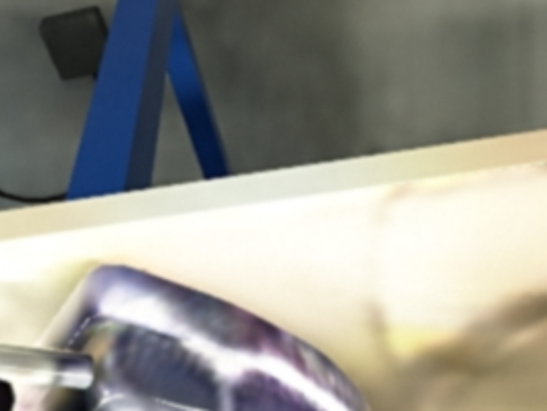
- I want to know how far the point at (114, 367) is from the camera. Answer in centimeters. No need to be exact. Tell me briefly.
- I'd say 29 cm.
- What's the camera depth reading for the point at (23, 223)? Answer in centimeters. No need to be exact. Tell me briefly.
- 32 cm.
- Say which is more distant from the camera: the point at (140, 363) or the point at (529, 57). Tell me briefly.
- The point at (529, 57) sits farther back.
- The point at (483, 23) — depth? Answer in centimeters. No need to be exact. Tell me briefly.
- Roughly 105 cm.
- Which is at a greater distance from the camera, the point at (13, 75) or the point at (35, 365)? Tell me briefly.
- Probably the point at (13, 75).
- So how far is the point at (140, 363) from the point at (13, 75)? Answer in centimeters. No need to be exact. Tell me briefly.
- My estimate is 87 cm.
